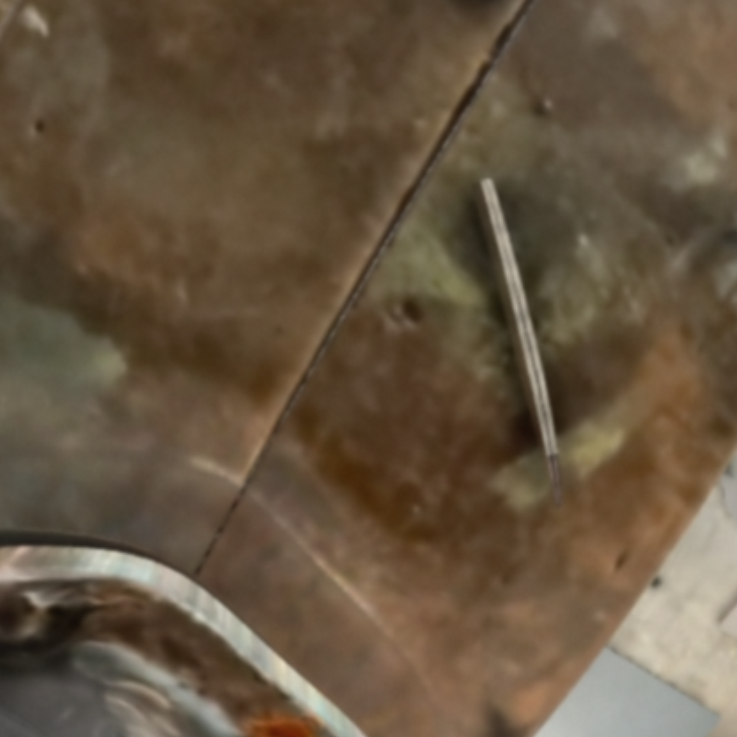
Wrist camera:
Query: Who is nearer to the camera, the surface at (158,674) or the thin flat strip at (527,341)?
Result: the surface at (158,674)
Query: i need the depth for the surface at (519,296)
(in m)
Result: It's 0.224 meters away.
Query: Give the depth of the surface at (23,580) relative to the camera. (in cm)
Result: Roughly 13.3 centimeters.
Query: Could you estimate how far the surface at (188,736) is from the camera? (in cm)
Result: 15.5 centimeters from the camera.
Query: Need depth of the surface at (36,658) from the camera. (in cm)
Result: It's roughly 14.1 centimeters from the lens.
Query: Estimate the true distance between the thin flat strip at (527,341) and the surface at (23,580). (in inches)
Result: Around 6.5 inches.
